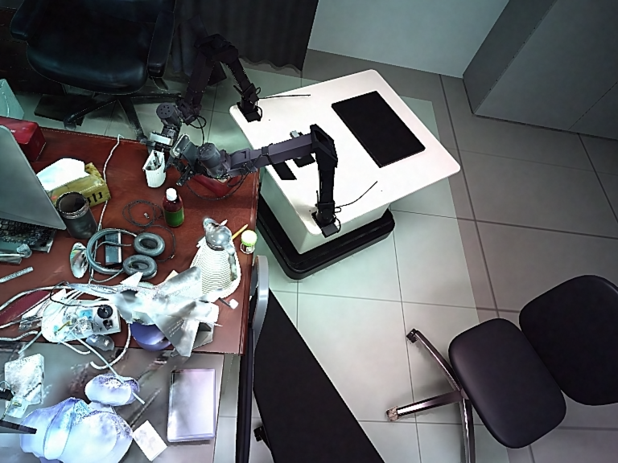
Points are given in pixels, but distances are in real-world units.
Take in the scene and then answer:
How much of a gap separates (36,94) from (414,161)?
85.32 inches

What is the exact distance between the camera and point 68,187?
128.9 centimetres

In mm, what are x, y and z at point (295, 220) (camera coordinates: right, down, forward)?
(-61, -50, 1926)

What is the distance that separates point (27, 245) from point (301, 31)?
214.0cm

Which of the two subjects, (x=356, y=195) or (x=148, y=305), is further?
(x=356, y=195)

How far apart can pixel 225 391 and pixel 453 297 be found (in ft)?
4.264

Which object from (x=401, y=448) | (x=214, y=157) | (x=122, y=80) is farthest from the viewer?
(x=122, y=80)

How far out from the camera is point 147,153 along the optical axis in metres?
1.527

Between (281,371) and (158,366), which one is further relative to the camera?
(281,371)

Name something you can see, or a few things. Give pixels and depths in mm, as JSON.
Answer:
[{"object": "dark grey headphones", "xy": [134, 264], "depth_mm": 1263}, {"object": "black thermos", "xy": [74, 210], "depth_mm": 1288}, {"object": "leather chair", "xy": [108, 34], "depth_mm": 2105}]

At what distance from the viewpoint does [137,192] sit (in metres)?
1.435

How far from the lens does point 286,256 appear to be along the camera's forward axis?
6.627ft

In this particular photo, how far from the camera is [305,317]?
2.070 metres

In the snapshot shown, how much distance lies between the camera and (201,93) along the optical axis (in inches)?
57.21

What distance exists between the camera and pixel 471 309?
7.543 ft

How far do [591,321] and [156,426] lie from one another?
147.2cm

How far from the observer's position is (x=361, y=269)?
2.279 metres

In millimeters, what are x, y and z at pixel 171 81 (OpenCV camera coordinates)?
(-881, -964, 2696)
